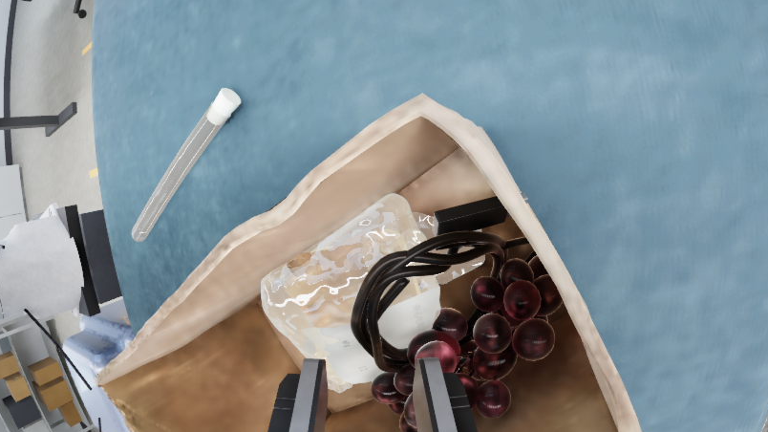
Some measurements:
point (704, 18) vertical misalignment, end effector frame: 0.156 m up
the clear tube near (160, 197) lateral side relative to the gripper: Left
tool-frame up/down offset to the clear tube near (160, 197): 0.011 m down
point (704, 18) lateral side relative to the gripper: Right
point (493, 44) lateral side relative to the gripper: Right
